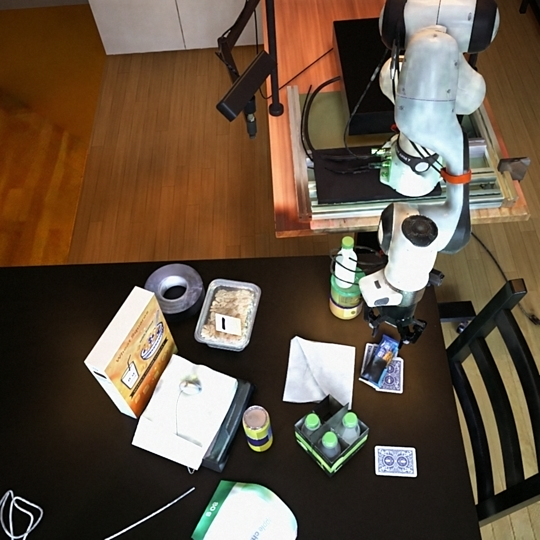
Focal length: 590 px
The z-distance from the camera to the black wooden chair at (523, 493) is 1.14m.
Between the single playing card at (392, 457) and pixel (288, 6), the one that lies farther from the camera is pixel (288, 6).
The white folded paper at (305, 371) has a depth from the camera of 1.44m.
